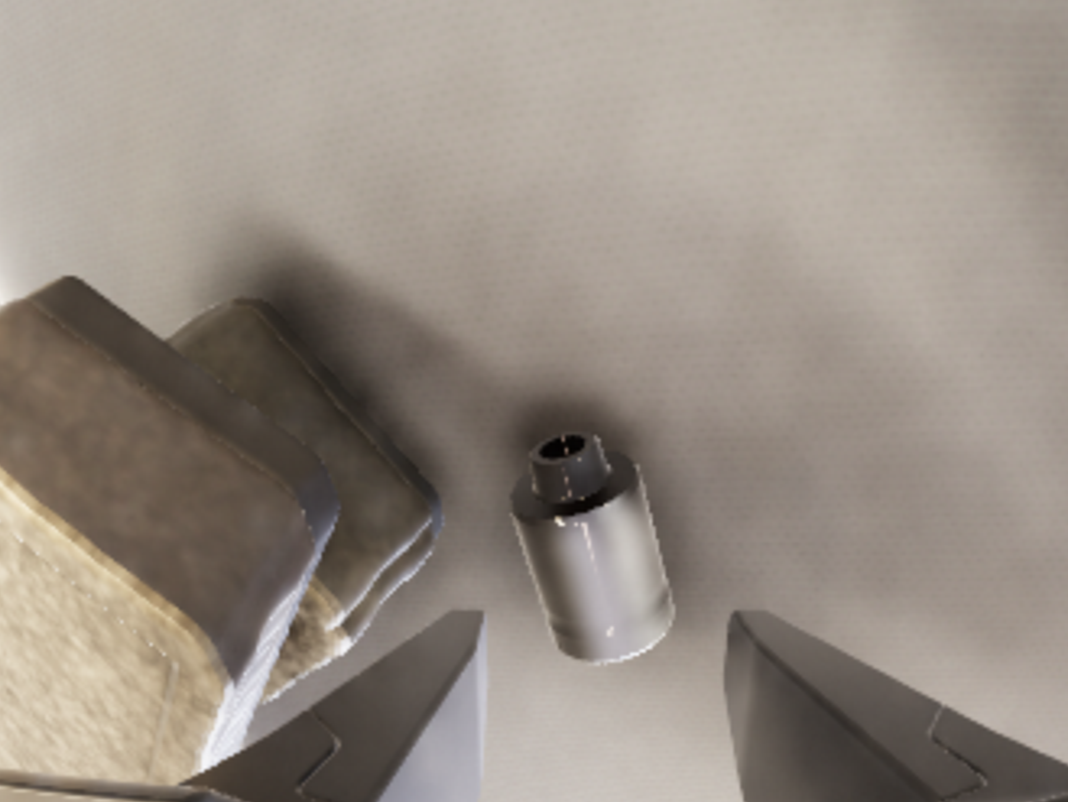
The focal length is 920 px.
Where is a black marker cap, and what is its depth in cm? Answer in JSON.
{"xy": [598, 573], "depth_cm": 11.8}
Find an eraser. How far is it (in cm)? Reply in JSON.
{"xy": [69, 501], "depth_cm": 8.1}
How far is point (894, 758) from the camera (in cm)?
6.4
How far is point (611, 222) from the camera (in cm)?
10.9
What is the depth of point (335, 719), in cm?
7.3
